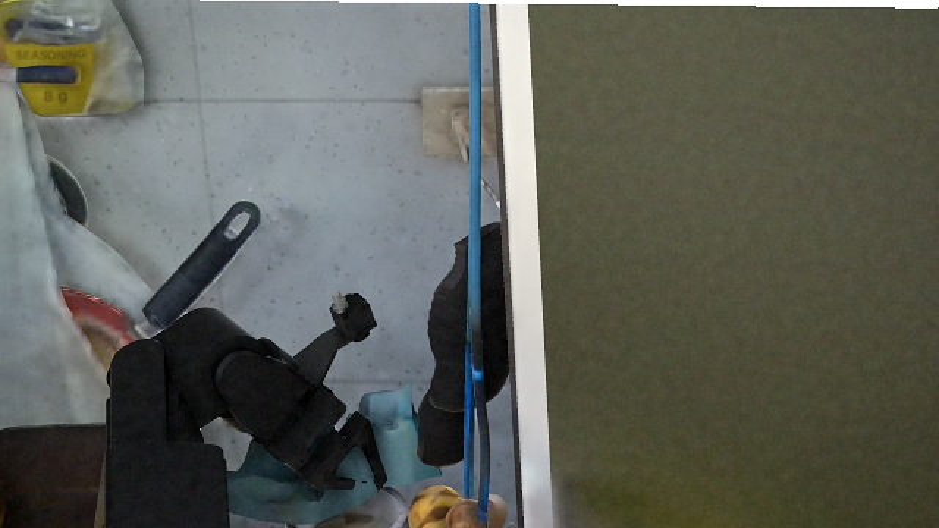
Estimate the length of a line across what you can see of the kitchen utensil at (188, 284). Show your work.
Physical size ~ 3.2 cm
Edge pixels: (174, 272), (201, 296)
Apparent size = sqrt((201 - 174)**2 + (296 - 272)**2) = 36 px
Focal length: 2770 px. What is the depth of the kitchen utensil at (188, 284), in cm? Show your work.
Distance = focal length * physical size / apparent size = 2770 * 3.2 / 36 = 246.2 cm
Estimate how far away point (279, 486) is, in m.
2.17
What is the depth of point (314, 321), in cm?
265.2
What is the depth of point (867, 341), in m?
1.66
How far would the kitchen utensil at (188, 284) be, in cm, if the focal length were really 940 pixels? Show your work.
Distance = focal length * physical size / apparent size = 940 * 3.2 / 36 = 83.6 cm
